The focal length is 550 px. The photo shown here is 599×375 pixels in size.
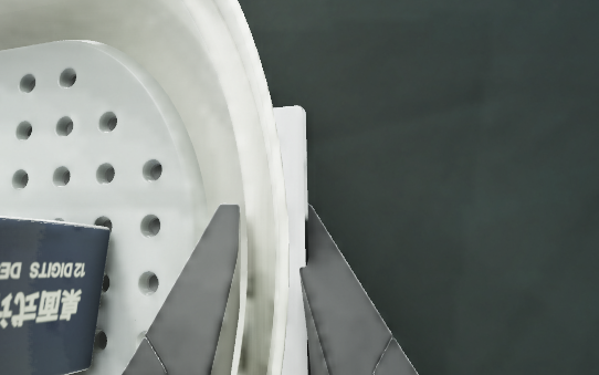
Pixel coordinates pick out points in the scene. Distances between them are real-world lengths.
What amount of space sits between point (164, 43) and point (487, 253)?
0.110m

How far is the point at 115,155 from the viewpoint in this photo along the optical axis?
0.520ft

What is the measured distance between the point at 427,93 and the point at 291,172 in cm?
8.1

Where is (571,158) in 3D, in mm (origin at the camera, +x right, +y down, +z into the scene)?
(71, -8, 151)

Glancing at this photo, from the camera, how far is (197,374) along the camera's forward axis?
7.5cm

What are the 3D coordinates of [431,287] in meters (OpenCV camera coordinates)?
(0.036, 0.027, 0.156)

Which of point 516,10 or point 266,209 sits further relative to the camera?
point 516,10

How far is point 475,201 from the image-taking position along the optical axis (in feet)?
0.512

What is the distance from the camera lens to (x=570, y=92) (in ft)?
0.503

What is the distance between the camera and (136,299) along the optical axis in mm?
150

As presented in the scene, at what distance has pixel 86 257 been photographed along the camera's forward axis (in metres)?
0.144

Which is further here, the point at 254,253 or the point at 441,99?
the point at 441,99

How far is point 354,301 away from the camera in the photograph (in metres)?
0.088

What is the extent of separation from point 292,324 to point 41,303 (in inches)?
2.75

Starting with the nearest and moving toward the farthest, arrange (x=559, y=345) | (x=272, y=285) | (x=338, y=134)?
(x=272, y=285) < (x=559, y=345) < (x=338, y=134)

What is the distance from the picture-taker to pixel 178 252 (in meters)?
0.149

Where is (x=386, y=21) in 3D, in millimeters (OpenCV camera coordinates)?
(26, -51, 170)

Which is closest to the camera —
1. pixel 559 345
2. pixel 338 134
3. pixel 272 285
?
pixel 272 285

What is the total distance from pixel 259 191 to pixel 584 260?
0.090 metres

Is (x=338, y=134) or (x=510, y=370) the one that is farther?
(x=338, y=134)

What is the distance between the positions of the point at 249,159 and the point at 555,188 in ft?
0.286

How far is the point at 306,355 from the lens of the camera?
91 mm

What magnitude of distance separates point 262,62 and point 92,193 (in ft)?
0.222
